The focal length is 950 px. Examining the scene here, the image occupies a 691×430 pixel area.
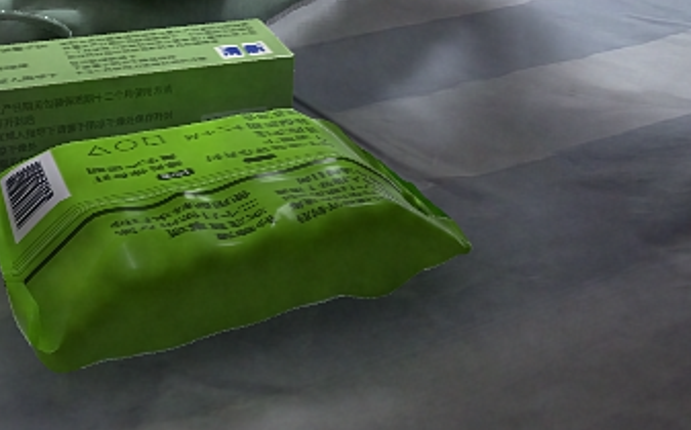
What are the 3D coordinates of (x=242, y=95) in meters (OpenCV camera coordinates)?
(-0.034, -0.040, 0.312)

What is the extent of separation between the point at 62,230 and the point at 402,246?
0.277 ft

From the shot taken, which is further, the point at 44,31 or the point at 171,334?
the point at 44,31

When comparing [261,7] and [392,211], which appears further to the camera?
[261,7]

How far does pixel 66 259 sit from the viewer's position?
0.223 meters

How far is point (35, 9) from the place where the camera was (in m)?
0.330

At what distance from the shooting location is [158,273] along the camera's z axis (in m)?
0.213

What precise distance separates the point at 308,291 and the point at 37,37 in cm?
15.5

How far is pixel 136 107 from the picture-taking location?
0.298m

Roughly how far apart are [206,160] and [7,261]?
0.059 metres

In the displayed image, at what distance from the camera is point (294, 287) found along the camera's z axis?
0.762 feet

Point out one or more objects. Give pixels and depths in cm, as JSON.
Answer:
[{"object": "green plastic packet", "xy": [78, 248], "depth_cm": 22.3}, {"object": "long green carton", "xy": [140, 80], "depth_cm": 29.4}]

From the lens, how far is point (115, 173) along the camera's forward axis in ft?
0.814

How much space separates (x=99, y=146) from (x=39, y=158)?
0.66 inches

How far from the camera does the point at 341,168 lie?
0.831 feet

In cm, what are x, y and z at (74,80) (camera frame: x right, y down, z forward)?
(-8.3, -4.1, 28.5)

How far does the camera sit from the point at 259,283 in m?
0.226
